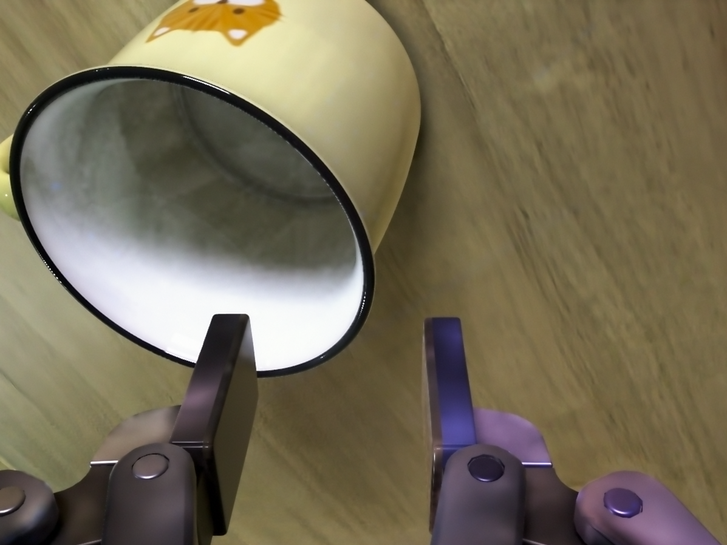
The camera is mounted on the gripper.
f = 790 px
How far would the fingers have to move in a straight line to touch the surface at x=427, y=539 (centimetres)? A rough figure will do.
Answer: Around 29 centimetres
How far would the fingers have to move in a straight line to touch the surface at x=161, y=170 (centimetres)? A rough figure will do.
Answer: Around 12 centimetres
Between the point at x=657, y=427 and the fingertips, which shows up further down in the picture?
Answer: The point at x=657, y=427
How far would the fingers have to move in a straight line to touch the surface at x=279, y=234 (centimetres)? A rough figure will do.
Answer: Around 12 centimetres
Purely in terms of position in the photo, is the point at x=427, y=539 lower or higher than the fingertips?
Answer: Lower
